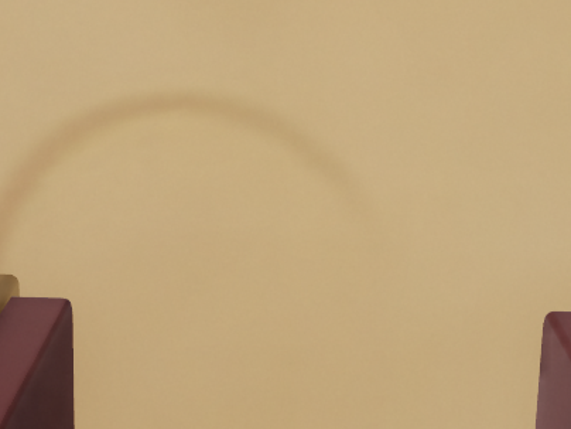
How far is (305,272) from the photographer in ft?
0.541

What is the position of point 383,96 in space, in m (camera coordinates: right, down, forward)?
(0.012, -0.014, 0.169)

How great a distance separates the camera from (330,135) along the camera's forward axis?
0.551 feet

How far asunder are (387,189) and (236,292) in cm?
2.2

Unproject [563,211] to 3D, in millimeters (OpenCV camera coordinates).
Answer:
(33, 0, 167)

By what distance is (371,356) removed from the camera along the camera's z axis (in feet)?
0.536

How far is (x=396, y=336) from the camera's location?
0.538 ft

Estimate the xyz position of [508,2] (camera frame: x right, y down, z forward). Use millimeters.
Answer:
(27, -26, 172)

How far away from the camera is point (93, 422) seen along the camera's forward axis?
161 millimetres

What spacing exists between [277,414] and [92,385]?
0.071ft

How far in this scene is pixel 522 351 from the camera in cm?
16.4

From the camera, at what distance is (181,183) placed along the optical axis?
0.545 ft

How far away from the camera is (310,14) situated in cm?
17.0

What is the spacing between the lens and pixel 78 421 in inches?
6.33

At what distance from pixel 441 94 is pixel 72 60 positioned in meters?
0.045

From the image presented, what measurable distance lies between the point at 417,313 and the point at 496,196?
0.056 feet

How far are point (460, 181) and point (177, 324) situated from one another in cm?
3.8

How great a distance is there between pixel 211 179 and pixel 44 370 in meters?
0.104
